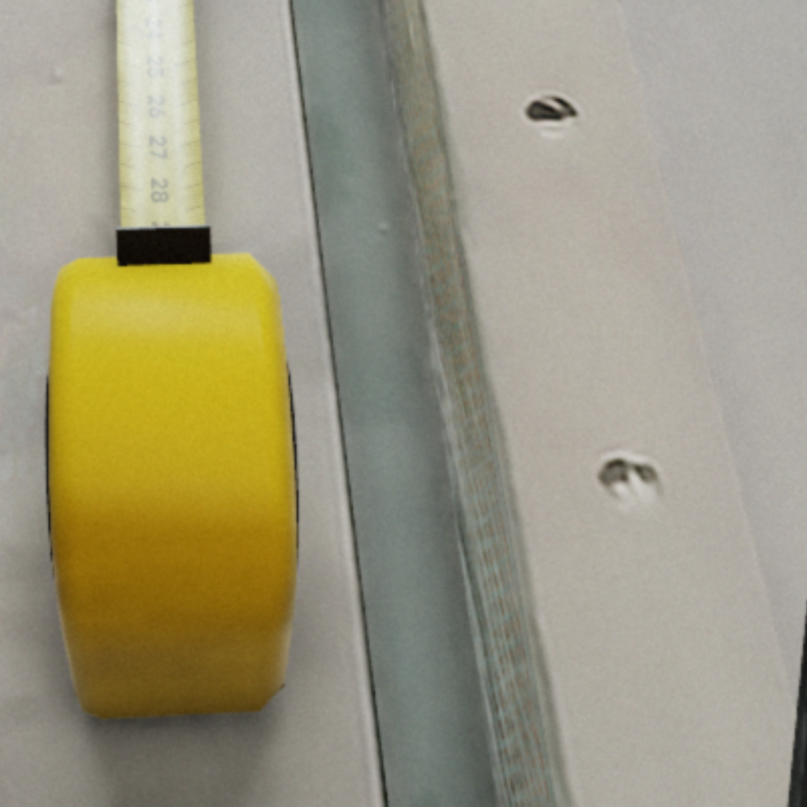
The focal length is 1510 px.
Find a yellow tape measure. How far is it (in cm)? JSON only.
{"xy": [212, 380], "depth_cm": 19.8}
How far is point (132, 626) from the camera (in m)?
0.200
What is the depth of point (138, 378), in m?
0.198
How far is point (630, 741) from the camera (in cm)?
21.3
